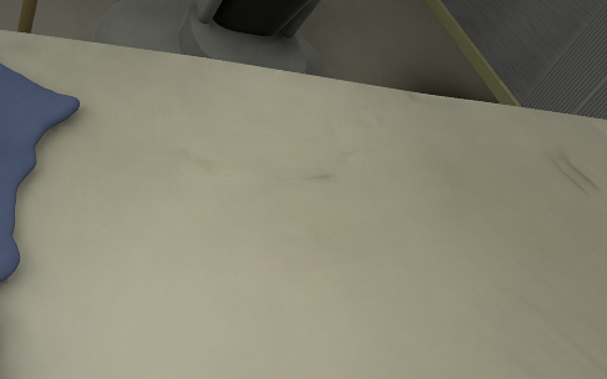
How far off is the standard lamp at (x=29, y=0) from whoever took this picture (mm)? Around 826 mm
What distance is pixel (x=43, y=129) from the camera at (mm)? Around 591 mm
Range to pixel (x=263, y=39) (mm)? Around 1242 mm
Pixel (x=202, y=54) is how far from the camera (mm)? Around 1139 mm
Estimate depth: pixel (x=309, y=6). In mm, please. Around 1198 mm
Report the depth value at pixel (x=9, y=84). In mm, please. Around 612 mm
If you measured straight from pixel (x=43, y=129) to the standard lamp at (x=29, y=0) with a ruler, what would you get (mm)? Around 334 mm
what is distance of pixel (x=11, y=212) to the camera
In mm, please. Around 517 mm
